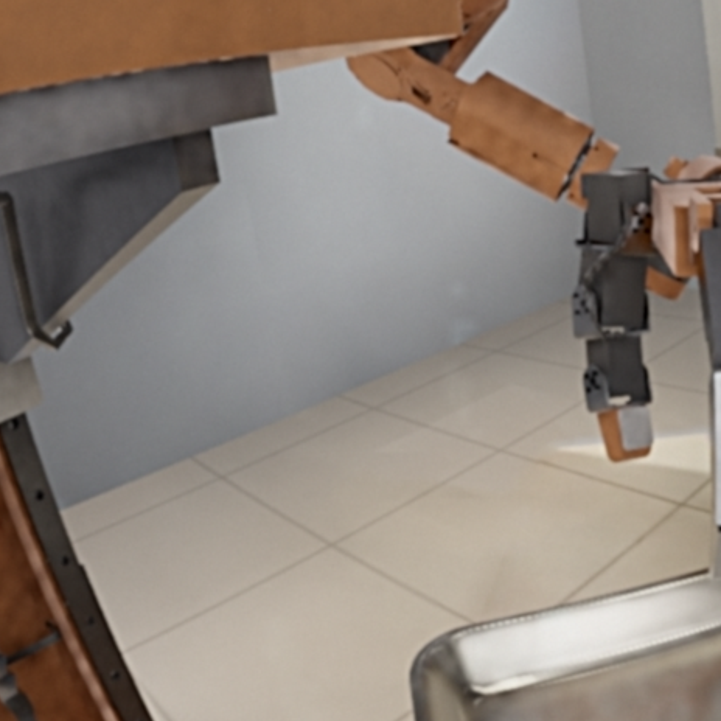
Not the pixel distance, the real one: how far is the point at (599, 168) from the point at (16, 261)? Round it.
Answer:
48 cm
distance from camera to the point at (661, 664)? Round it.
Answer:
33 cm
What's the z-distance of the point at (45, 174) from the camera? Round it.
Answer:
24 cm
